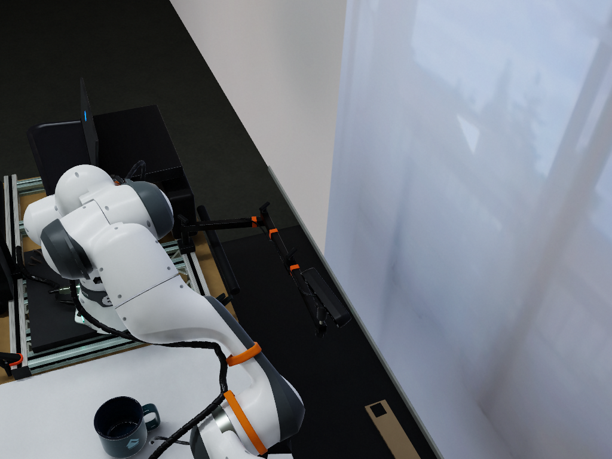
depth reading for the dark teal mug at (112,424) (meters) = 1.32
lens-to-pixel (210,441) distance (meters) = 0.87
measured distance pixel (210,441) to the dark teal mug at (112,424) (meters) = 0.55
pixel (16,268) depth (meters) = 1.60
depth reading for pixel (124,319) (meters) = 0.88
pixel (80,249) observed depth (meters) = 0.92
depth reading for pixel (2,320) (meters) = 1.54
